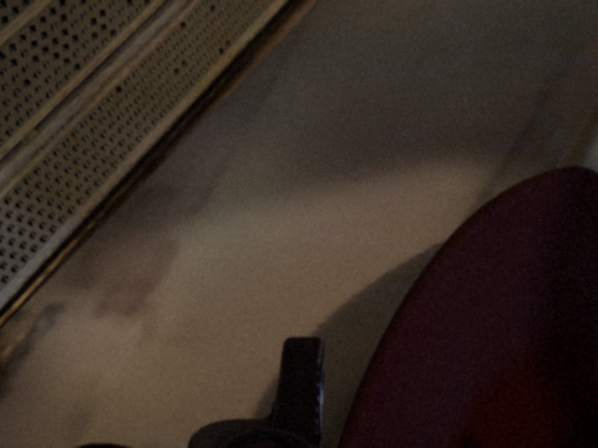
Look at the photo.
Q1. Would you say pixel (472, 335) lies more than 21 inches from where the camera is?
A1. no

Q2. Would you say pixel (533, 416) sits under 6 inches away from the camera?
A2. no

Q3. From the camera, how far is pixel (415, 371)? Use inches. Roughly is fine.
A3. 8 inches

